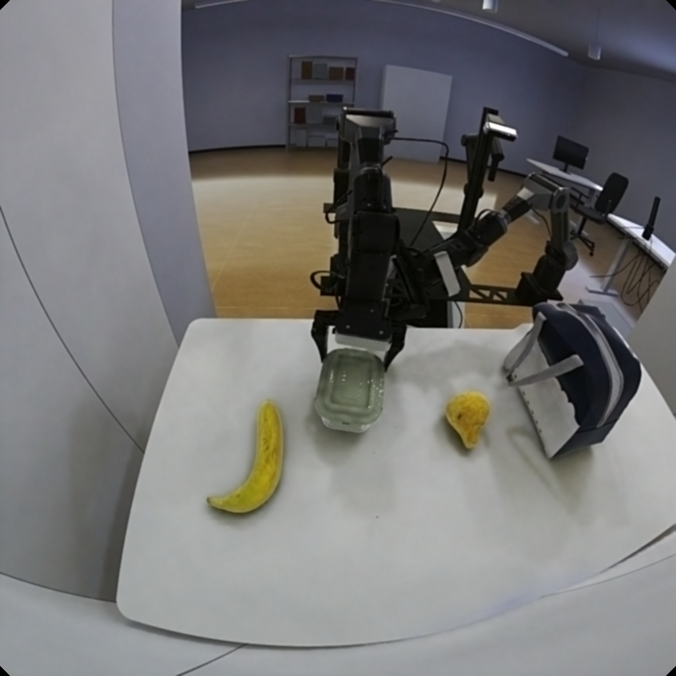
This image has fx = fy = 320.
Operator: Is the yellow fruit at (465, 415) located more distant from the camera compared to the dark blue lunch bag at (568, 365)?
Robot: yes
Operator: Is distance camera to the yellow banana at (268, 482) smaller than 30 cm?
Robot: no
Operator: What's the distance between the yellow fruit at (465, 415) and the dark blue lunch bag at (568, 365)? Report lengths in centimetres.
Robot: It comes to 17.8 cm.
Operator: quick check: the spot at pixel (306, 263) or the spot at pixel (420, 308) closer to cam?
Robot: The spot at pixel (420, 308) is closer.
